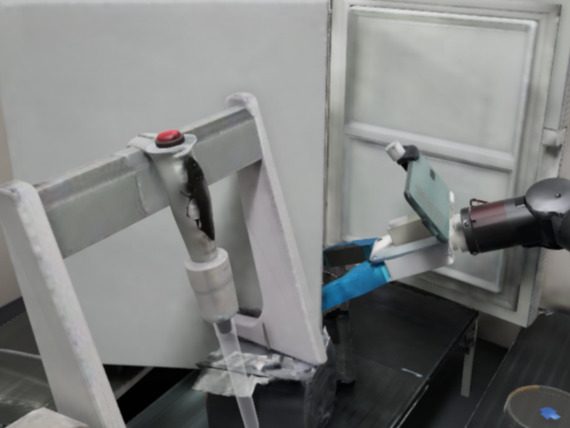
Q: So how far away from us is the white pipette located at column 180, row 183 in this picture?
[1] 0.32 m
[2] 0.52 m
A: 2
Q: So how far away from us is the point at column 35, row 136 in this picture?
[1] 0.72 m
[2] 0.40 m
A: 1
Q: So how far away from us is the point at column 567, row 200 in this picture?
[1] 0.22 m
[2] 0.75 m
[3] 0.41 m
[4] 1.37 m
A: 2
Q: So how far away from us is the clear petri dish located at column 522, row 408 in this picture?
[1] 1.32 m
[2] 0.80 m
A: 2
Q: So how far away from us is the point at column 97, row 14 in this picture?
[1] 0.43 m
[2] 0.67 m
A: 2
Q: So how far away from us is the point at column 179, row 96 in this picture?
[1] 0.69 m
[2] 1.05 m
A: 1
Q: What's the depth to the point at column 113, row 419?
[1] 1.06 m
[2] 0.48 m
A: 2
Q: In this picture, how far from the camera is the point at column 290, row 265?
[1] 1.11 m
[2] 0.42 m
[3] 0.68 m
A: 3
